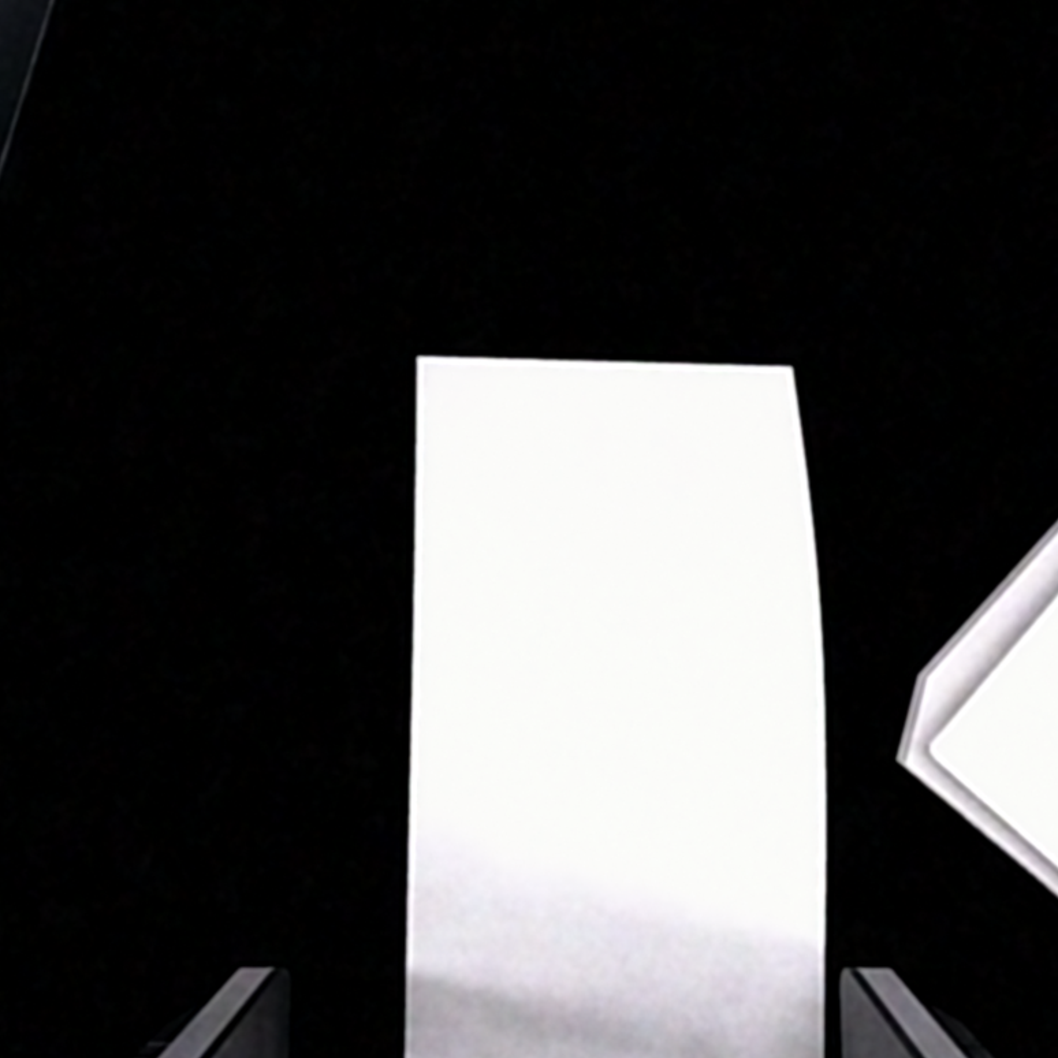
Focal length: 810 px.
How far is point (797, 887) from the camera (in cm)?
13.1
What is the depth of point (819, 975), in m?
0.130
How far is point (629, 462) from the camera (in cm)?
13.9
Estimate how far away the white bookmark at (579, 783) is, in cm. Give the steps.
True span ≈ 6.8 cm
Edge pixels: (410, 783), (824, 783)
Span in pixels = 824 - 410 = 414 px
Distance from the camera = focal length · true span / span in pixels = 810 · 6.8 / 414 = 13.3 cm
